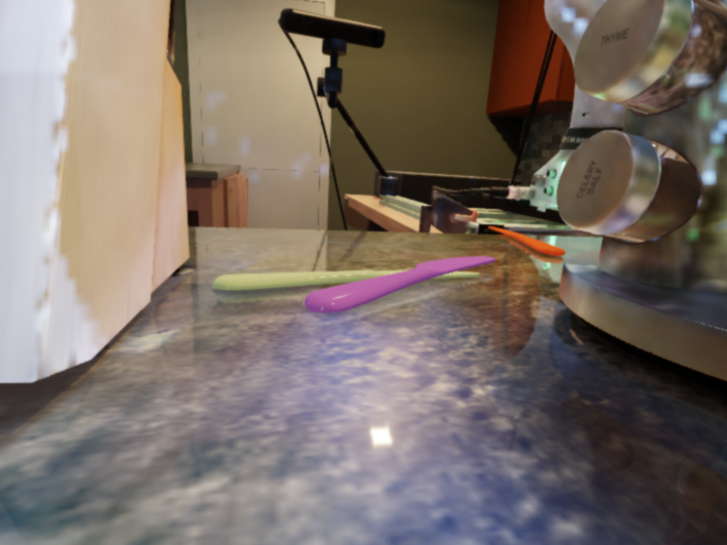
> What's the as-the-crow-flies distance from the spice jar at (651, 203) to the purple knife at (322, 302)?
14.8 centimetres
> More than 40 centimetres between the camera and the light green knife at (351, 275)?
no
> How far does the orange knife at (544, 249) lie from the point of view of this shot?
39.5 centimetres
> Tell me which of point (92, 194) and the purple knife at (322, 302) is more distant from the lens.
the purple knife at (322, 302)
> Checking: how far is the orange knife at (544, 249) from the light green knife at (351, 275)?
21.6 centimetres
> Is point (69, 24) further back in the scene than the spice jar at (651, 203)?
no
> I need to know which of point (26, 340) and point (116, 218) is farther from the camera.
point (116, 218)
